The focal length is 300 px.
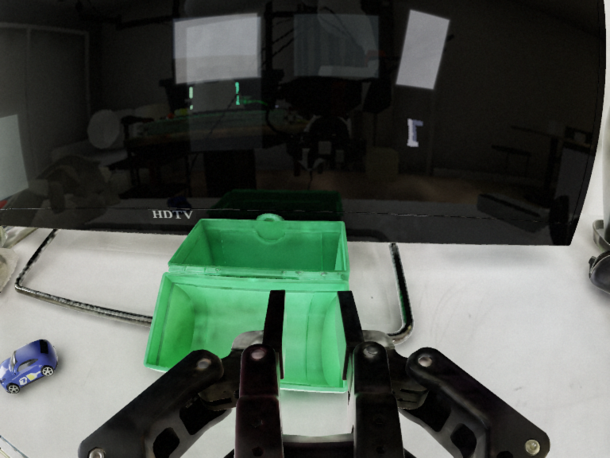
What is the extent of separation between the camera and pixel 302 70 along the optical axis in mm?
221

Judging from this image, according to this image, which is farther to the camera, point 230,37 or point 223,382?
point 230,37

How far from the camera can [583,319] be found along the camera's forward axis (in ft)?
0.687

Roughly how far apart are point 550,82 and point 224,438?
404 millimetres

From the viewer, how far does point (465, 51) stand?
19.9cm

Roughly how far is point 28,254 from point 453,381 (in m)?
0.535

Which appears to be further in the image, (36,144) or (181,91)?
(36,144)

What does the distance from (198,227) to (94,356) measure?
15.6cm

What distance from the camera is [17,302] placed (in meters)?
0.233

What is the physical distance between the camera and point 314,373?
196 millimetres

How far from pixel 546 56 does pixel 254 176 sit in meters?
0.314

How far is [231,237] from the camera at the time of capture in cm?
28.1

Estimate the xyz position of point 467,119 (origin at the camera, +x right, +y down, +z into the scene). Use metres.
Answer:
(0.145, -0.097, 0.226)

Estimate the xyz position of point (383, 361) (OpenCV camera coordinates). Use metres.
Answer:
(0.026, 0.043, 0.089)

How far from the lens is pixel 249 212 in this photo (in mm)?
280

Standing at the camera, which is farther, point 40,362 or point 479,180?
point 479,180

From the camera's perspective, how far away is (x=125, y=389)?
0.568ft

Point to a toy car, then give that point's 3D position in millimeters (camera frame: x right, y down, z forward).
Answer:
(19, 373), at (-236, 119, 143)
